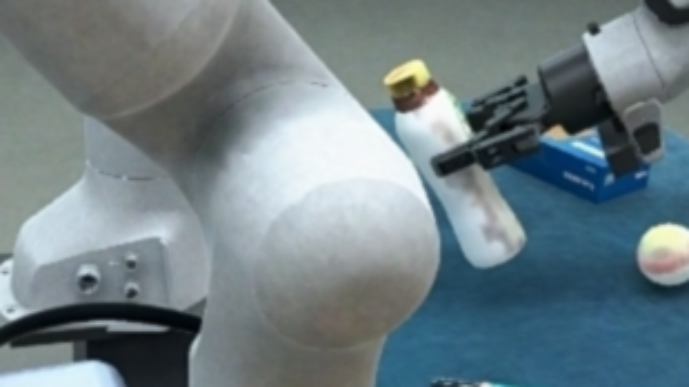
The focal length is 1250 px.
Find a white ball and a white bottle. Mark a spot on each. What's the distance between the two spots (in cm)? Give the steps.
White ball: pixel (663, 247), depth ≈ 127.3 cm
White bottle: pixel (427, 132), depth ≈ 116.9 cm
Offset across the image ≈ 27.8 cm
Depth offset = 127.3 - 116.9 = 10.4 cm
Straight-line distance = sqrt(offset across the image^2 + depth offset^2) = sqrt(27.8^2 + 10.4^2) = 29.7 cm
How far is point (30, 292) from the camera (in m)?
1.191
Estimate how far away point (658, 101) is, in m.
1.117
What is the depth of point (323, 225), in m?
0.570
